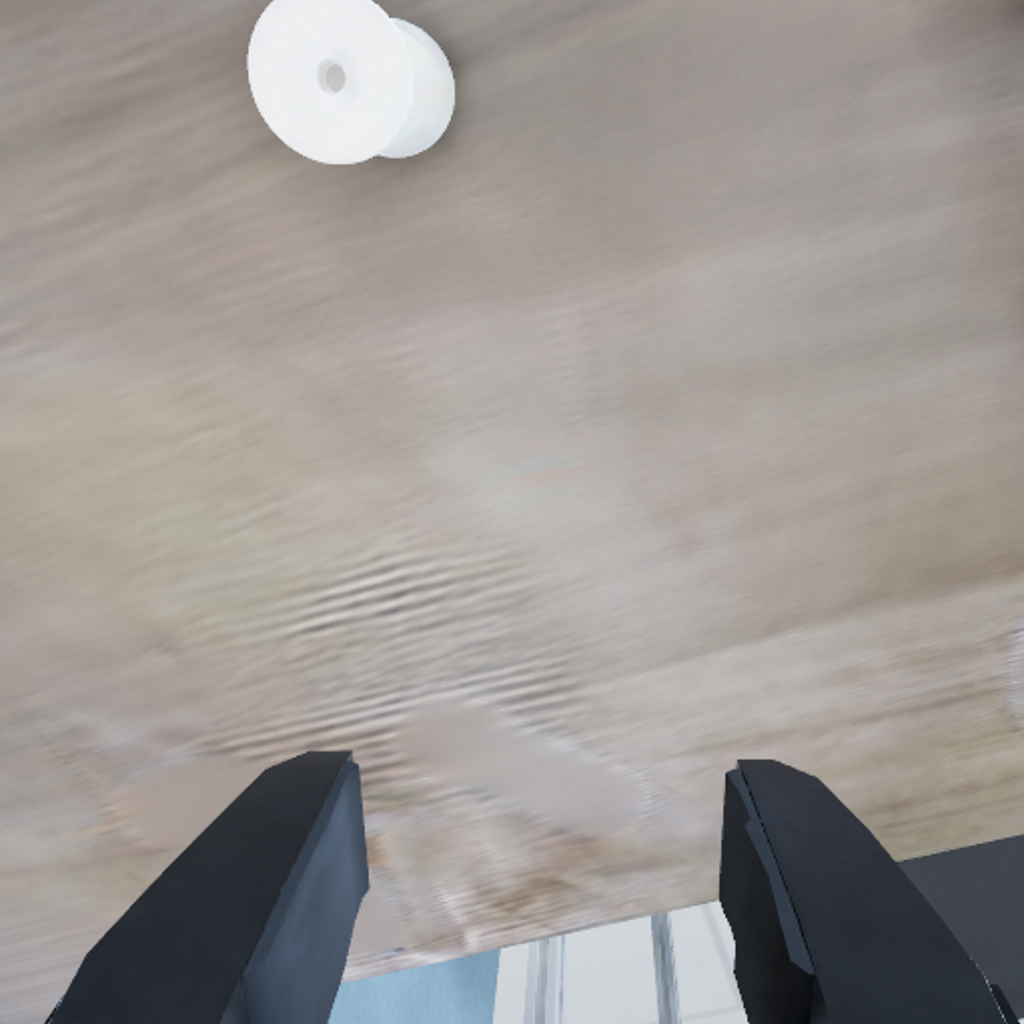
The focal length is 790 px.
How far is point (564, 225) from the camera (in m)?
0.20
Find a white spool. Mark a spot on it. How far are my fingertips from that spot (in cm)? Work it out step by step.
Where the fingertips would meet: pixel (543, 814), depth ≈ 11.5 cm
White spool: pixel (349, 97), depth ≈ 14.2 cm
Forward = object depth − fingertip depth = 14.2 − 11.5 = 2.7 cm
Right of the fingertips ≈ -3.6 cm
Down from the fingertips ≈ -11.7 cm
Distance = √(forward² + right² + down²) = √(2.7² + (-3.6)² + (-11.7)²) = 12.5 cm
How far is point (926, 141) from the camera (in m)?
0.19
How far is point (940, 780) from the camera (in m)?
0.26
